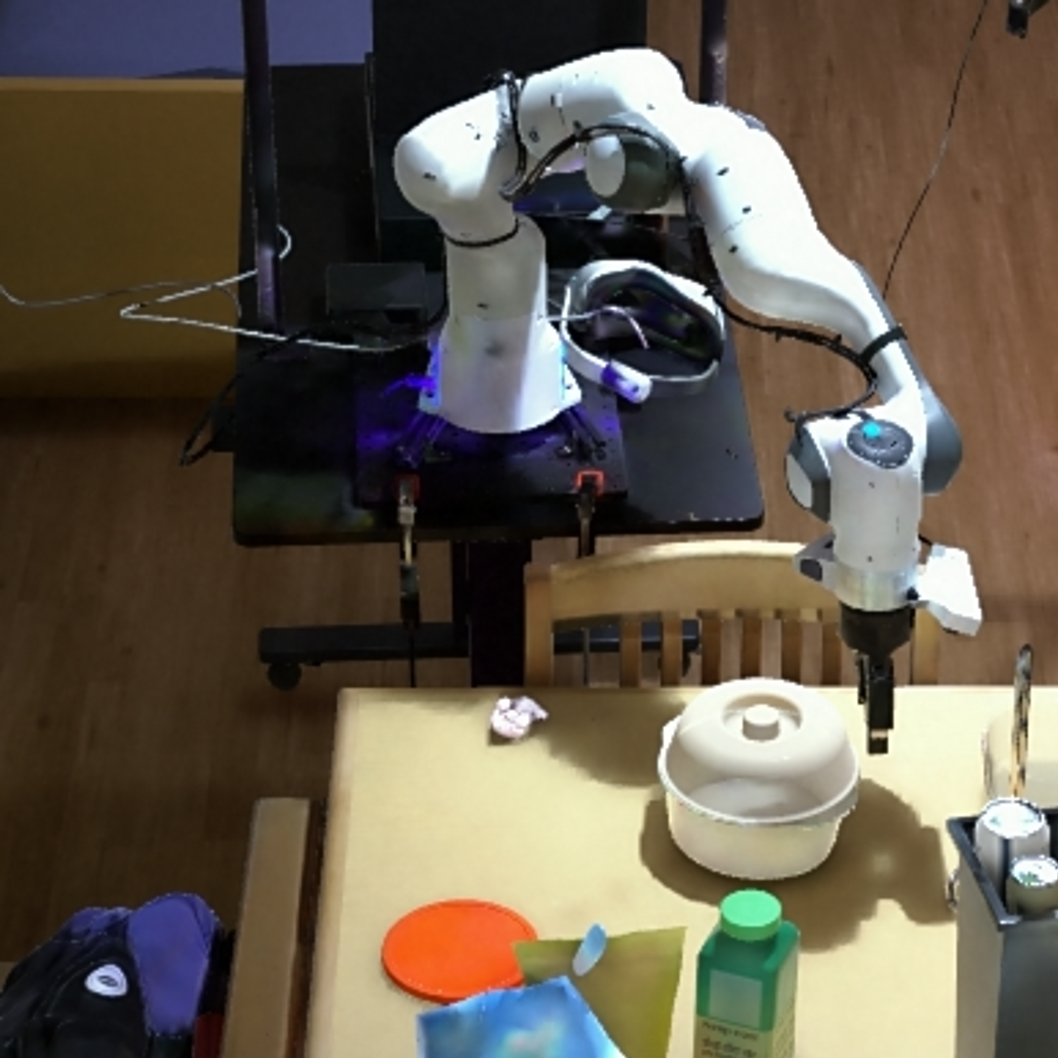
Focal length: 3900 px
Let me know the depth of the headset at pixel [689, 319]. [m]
4.70 meters
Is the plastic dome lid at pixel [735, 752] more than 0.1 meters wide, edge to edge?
yes
